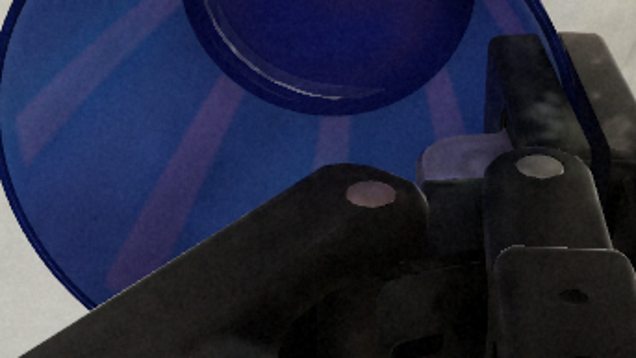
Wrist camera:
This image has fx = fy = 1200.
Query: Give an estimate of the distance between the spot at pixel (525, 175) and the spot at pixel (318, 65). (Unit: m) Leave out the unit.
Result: 0.11
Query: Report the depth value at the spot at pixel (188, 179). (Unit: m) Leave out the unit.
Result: 0.20
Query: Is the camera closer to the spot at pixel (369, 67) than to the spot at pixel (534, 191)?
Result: nope
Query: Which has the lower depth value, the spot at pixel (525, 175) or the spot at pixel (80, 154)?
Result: spot at pixel (525, 175)
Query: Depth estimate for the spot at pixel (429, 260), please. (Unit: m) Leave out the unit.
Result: 0.12
